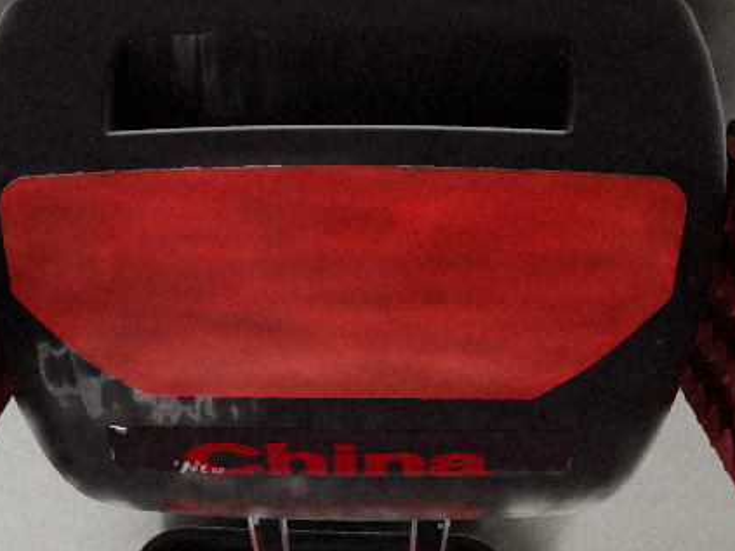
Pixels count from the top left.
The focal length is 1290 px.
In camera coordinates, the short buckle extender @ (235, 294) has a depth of 8.3 centimetres.
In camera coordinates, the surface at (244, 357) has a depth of 8.4 centimetres.
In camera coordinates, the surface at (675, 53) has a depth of 8.9 centimetres.
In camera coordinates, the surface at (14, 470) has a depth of 16.9 centimetres.
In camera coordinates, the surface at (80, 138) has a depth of 8.4 centimetres.
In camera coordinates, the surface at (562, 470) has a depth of 9.5 centimetres.
